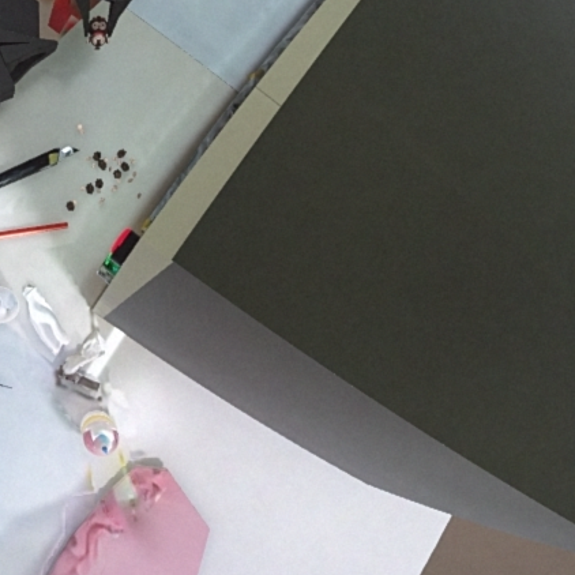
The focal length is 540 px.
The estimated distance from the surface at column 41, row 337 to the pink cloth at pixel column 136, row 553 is 255 mm.
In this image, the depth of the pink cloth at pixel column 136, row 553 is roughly 523 mm.
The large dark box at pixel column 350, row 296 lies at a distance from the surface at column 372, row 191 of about 46 mm.
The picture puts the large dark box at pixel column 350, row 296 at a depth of 214 mm.
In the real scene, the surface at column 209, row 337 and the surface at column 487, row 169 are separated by 167 mm, point to point.
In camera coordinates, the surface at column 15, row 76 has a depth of 459 mm.
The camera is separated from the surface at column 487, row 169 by 252 mm.
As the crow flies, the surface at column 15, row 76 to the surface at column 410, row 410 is 474 mm.
